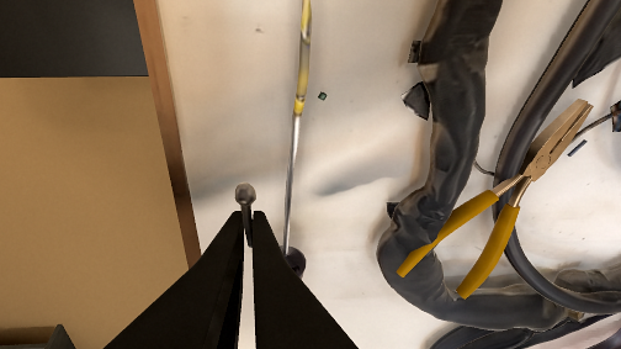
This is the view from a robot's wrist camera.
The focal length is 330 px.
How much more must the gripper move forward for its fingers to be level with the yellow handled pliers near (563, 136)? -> About 5.9 cm, forward only.
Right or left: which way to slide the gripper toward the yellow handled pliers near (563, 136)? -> Hmm, right.
